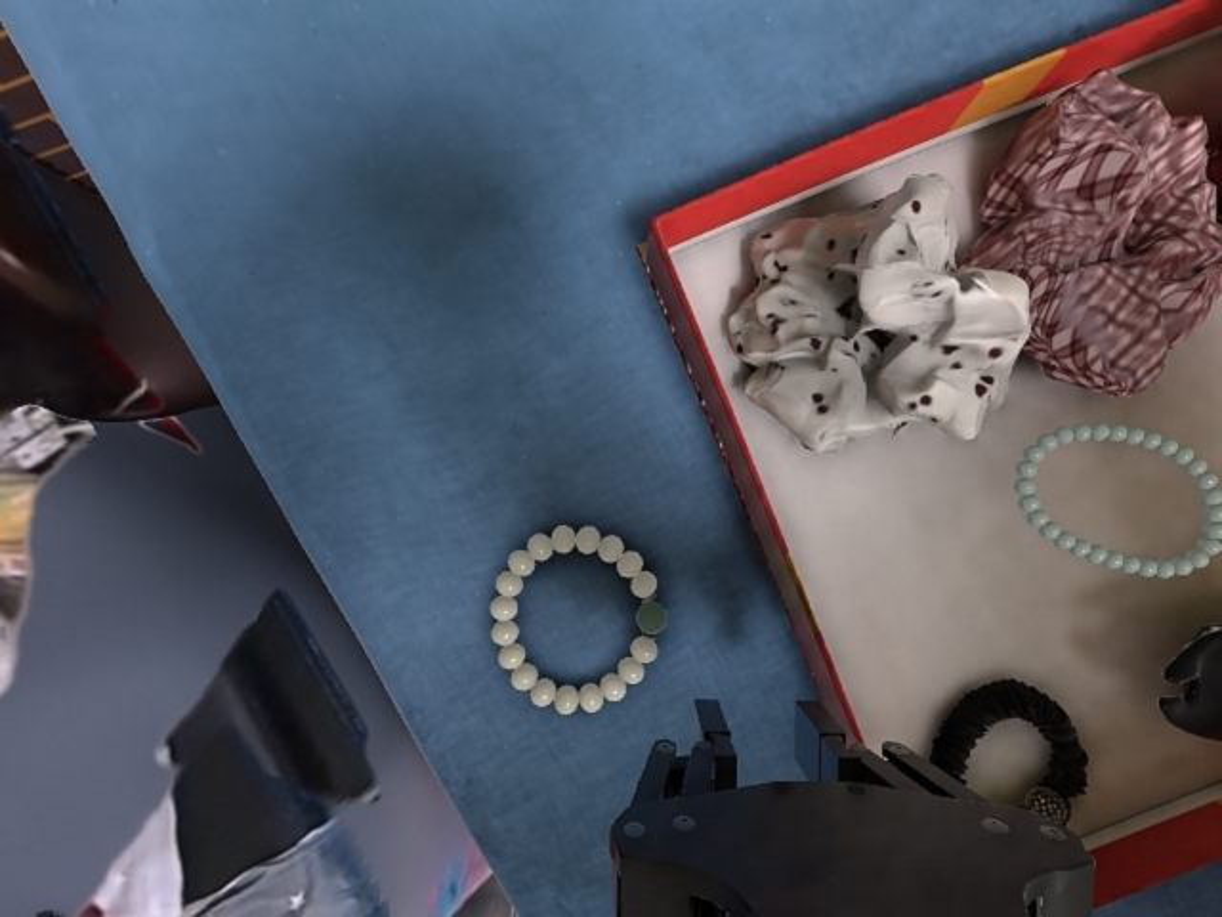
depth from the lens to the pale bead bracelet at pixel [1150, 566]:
218 mm.
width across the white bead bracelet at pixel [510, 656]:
62 mm.
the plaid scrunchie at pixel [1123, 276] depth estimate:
193 mm.
